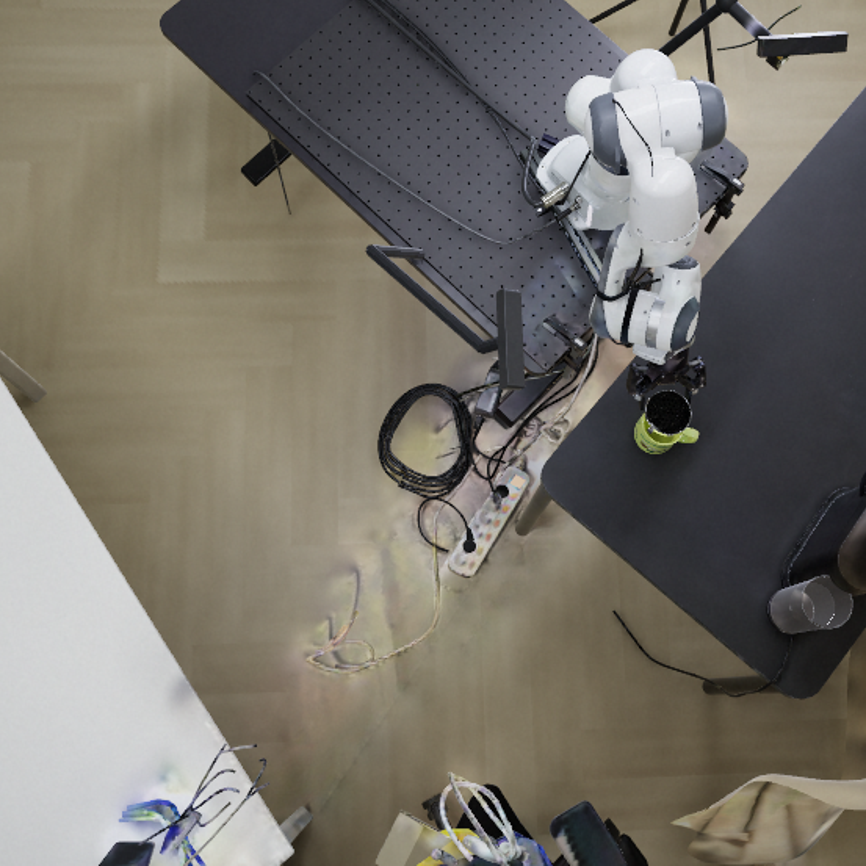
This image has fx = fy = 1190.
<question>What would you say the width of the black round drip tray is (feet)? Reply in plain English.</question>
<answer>Just about 0.3 feet.</answer>
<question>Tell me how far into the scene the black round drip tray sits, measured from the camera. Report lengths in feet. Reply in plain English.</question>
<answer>That's 7.5 feet.</answer>
